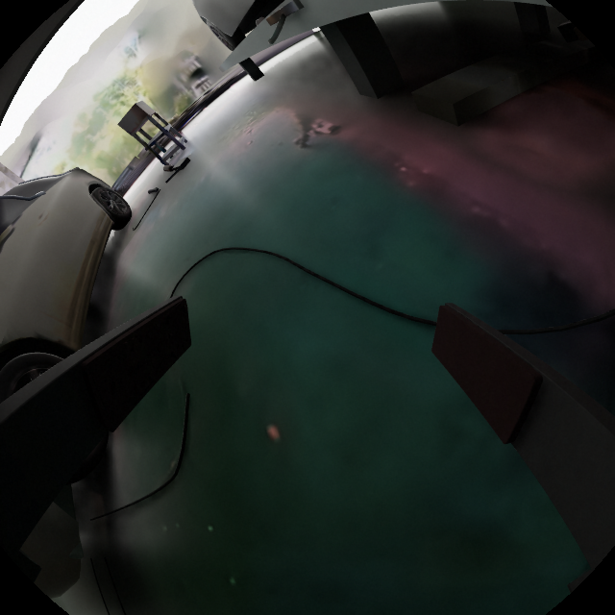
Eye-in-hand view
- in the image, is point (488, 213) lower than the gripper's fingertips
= No
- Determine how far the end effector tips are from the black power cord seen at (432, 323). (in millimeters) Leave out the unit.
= 389
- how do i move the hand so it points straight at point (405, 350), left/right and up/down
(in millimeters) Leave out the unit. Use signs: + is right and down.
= +160, +168
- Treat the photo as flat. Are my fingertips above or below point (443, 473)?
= Above
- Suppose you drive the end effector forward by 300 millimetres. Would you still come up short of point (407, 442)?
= No
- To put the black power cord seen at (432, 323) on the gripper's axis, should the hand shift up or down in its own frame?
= down
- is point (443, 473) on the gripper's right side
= Yes
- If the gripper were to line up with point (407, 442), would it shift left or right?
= right
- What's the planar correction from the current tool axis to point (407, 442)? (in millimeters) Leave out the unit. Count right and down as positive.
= +154, +284
